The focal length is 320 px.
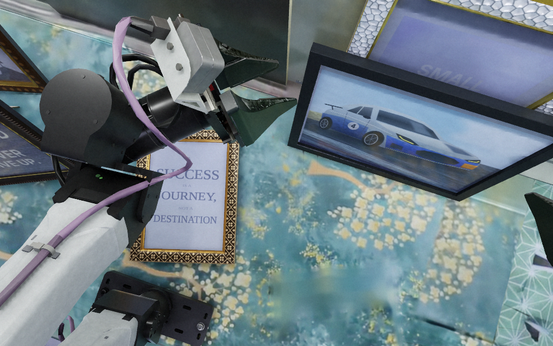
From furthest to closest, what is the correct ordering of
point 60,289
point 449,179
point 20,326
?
point 449,179, point 60,289, point 20,326

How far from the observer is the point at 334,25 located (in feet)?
1.262

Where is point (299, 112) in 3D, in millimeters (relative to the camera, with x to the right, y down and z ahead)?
(34, -91, 474)

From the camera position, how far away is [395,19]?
0.309 meters

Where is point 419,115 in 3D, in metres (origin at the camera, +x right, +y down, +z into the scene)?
(0.183, -0.073, 0.408)

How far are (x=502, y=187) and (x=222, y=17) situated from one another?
554 mm

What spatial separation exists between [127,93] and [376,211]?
0.468 metres

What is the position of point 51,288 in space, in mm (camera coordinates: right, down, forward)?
(-164, 84, 232)

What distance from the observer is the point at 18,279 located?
0.723 feet

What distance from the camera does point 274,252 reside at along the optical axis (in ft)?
1.858

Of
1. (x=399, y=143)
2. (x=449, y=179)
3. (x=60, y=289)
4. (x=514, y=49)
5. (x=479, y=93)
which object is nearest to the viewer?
(x=60, y=289)

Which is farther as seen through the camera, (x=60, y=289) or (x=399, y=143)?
(x=399, y=143)

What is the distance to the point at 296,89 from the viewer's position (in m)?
0.592

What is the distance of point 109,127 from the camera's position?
25.4 cm

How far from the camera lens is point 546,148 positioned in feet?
1.262

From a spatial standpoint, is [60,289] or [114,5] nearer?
[60,289]

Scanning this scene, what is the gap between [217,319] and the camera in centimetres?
55.6

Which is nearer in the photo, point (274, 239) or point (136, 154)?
point (136, 154)

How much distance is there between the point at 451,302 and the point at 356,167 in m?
0.285

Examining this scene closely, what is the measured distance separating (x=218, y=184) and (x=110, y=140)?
308 millimetres

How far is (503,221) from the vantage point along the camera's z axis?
1.858 feet

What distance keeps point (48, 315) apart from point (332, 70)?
1.184ft

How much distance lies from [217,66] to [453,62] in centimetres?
25.2
